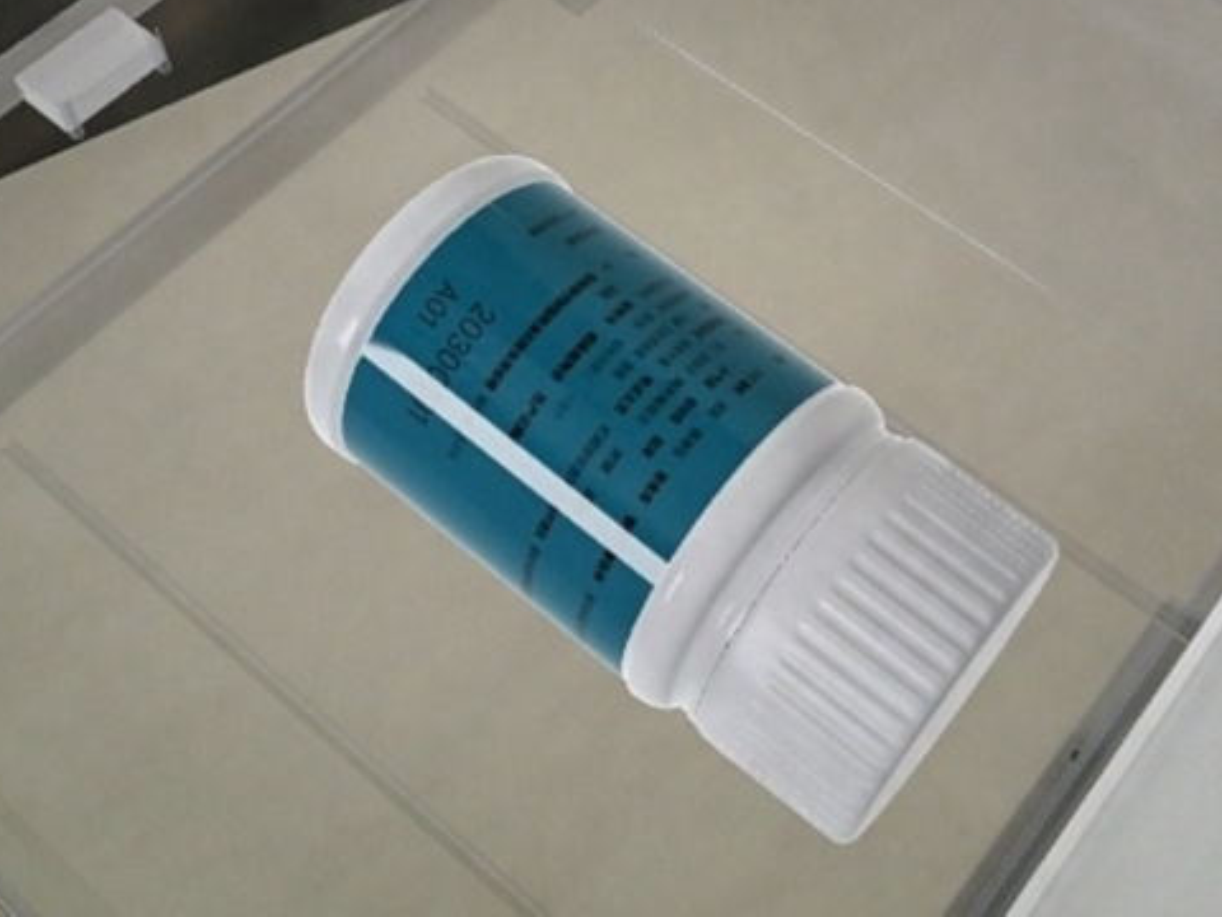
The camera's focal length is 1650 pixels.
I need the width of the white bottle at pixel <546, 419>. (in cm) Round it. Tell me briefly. 3 centimeters, roughly.
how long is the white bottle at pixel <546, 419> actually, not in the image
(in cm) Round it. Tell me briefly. around 5 centimeters
